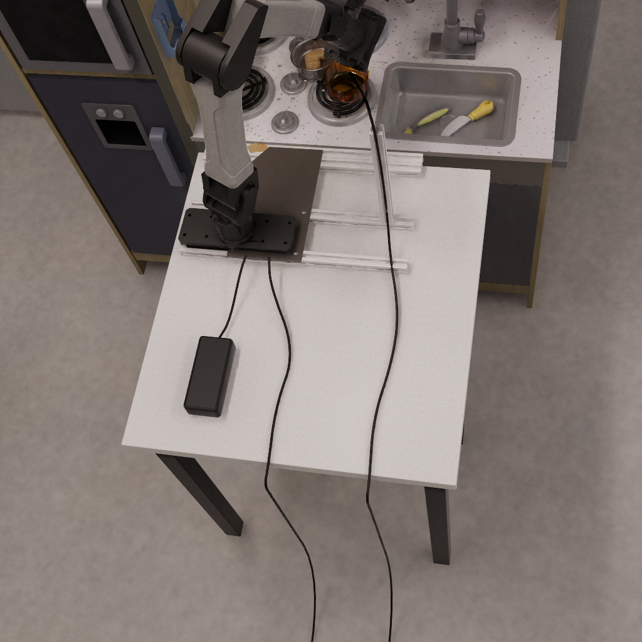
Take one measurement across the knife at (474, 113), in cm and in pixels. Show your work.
True size: about 11.4 cm
Edges: (442, 132), (493, 103)
Size in pixels = sqrt((493 - 442)^2 + (132 - 103)^2) = 59 px
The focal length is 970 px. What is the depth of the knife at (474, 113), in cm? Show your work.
Distance from the camera = focal length * true size / size in pixels = 970 * 11.4 / 59 = 187.4 cm
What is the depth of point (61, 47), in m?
1.716
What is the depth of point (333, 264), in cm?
166.5
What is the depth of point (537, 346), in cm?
226.1
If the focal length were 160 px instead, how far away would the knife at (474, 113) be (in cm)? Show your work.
Distance from the camera = focal length * true size / size in pixels = 160 * 11.4 / 59 = 30.9 cm
